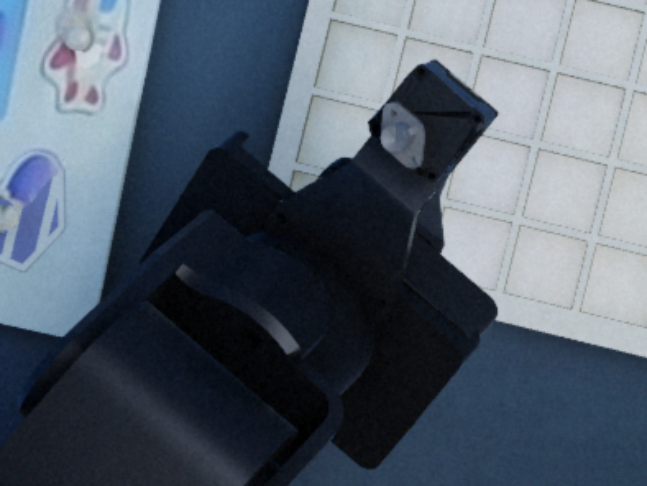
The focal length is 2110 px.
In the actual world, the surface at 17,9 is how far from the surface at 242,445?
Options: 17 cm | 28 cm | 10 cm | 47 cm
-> 28 cm
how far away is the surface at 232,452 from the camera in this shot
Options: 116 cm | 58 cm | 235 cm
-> 58 cm
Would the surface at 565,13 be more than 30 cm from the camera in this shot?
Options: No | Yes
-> Yes
